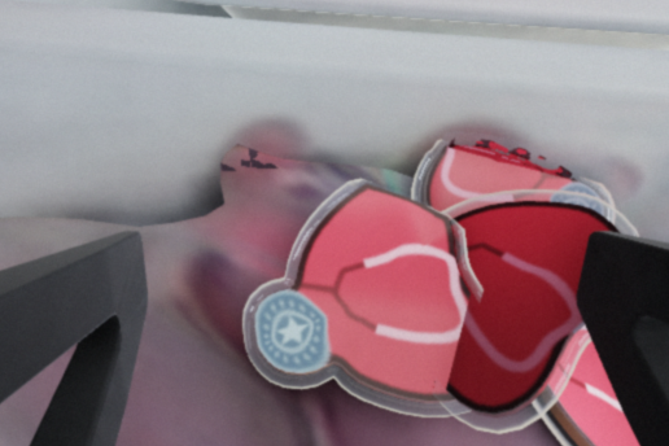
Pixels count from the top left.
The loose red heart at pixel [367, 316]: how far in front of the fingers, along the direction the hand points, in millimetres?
21mm ahead.
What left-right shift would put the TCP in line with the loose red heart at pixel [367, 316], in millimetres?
For the loose red heart at pixel [367, 316]: 5mm to the right.
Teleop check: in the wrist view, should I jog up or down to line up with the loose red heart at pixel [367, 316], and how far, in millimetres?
Approximately 26mm down.
